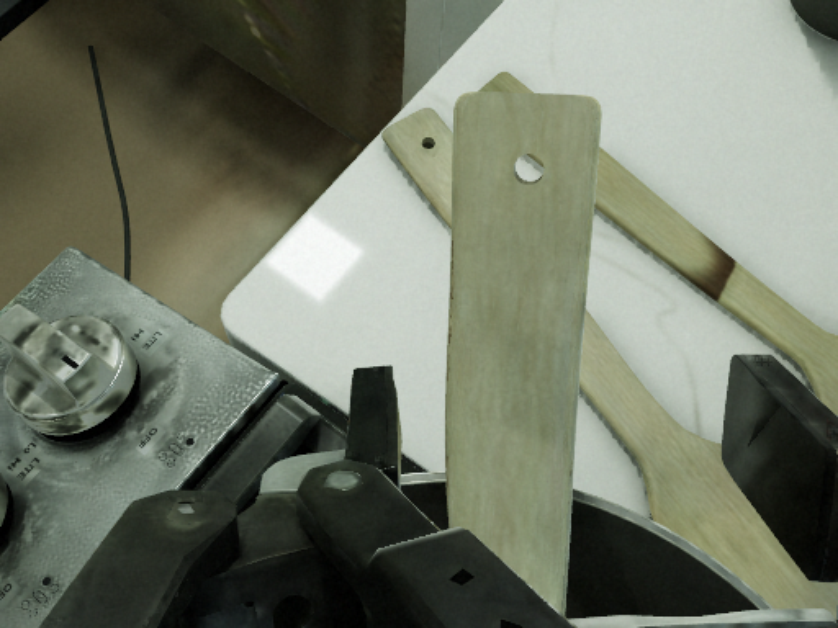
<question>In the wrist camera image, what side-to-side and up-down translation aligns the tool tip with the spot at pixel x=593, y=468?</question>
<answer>The move is 5.6 centimetres to the right and 11.7 centimetres down.</answer>
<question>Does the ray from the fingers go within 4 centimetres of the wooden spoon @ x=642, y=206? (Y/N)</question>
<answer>N.</answer>
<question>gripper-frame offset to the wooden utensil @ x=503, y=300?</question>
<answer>0.6 centimetres to the left, 1.0 centimetres up and 2.9 centimetres forward to reach the wooden utensil @ x=503, y=300.</answer>
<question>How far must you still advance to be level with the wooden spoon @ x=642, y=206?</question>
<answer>Approx. 26.2 centimetres.</answer>
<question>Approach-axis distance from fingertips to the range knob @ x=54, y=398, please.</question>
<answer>Close to 19.1 centimetres.</answer>
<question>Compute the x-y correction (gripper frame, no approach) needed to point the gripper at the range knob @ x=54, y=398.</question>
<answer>To center the range knob @ x=54, y=398 on the tool axis, the gripper moves 15.4 centimetres to the left and 8.3 centimetres down.</answer>
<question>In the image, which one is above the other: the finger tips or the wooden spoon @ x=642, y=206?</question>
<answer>The wooden spoon @ x=642, y=206 appears above the finger tips in the image.</answer>
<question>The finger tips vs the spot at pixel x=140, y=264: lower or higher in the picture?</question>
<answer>In the picture, the finger tips appear lower than the spot at pixel x=140, y=264.</answer>
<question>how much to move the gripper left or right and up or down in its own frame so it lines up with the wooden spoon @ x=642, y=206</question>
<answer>To center the wooden spoon @ x=642, y=206 on the tool axis, the gripper moves 9.1 centimetres to the right and 2.8 centimetres down.</answer>
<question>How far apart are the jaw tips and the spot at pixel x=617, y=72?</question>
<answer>About 33.6 centimetres straight-line.</answer>
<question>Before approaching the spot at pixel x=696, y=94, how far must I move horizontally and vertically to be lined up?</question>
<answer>Shift 12.9 centimetres to the right and 1.6 centimetres up.</answer>
